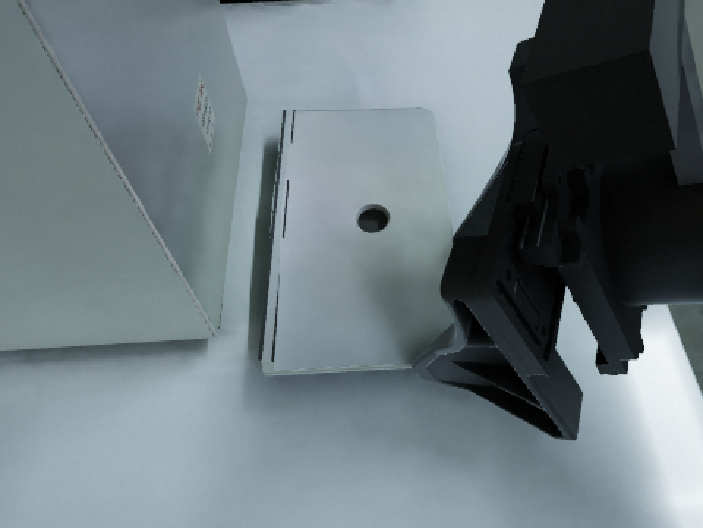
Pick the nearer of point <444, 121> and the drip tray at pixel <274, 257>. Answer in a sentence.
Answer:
Checking point <444, 121> against the drip tray at pixel <274, 257>, the one with less depth is the drip tray at pixel <274, 257>.
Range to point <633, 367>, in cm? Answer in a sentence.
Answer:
In camera coordinates, point <633, 367> has a depth of 28.4 centimetres.
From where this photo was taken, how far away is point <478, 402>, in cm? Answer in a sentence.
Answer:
The distance from the camera to point <478, 402> is 28.0 centimetres.
